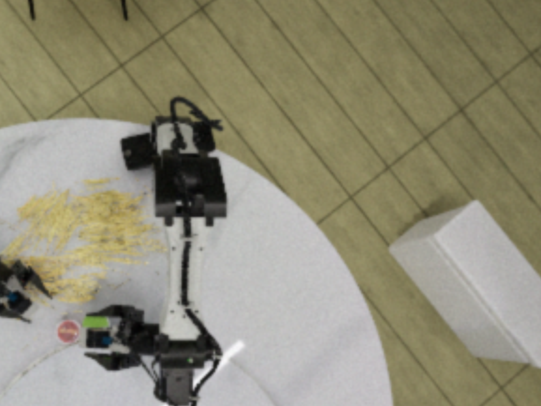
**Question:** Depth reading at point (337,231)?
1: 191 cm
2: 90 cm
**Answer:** 1

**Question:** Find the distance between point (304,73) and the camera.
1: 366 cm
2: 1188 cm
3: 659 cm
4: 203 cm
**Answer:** 4

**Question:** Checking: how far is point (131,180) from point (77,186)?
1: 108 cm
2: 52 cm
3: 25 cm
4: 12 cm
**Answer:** 4

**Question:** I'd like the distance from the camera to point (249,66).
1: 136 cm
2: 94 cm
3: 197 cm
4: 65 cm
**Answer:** 3

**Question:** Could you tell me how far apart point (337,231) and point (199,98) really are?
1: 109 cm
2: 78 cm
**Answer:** 2

